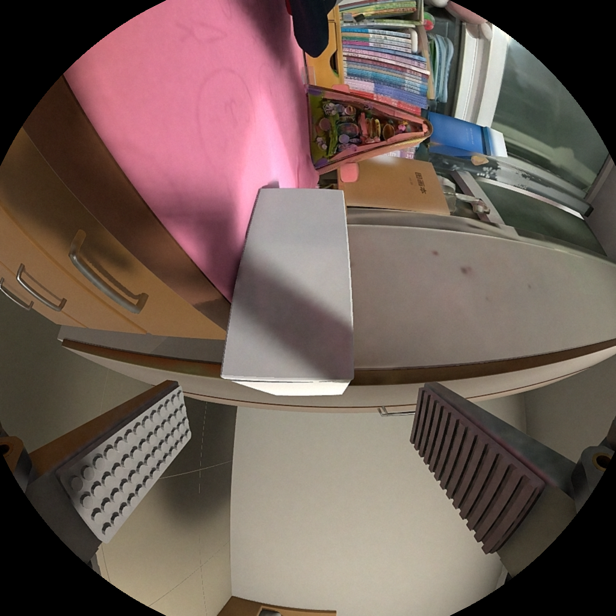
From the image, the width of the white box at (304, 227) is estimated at 5.1cm.
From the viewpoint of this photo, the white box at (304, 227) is 11.4cm away.
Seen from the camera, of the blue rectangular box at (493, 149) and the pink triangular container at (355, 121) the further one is the blue rectangular box.
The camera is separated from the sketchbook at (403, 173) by 45.8cm.
